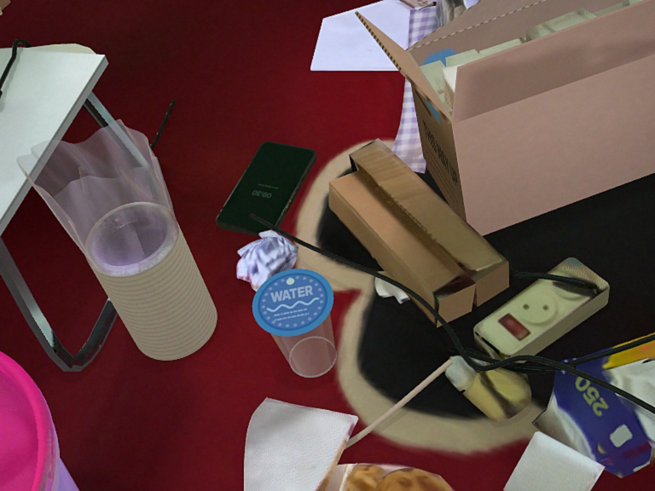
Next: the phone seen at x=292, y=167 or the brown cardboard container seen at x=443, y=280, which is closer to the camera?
The brown cardboard container.
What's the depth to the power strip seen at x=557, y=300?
About 0.910 m.
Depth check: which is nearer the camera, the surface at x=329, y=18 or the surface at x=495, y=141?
The surface at x=495, y=141.
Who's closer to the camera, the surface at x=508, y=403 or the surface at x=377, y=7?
The surface at x=508, y=403.
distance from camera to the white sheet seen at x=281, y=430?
About 0.873 m.
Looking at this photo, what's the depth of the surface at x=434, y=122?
About 0.961 m.
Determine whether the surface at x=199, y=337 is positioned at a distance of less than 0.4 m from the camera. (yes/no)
No.
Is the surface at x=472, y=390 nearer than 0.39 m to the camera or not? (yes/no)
No.
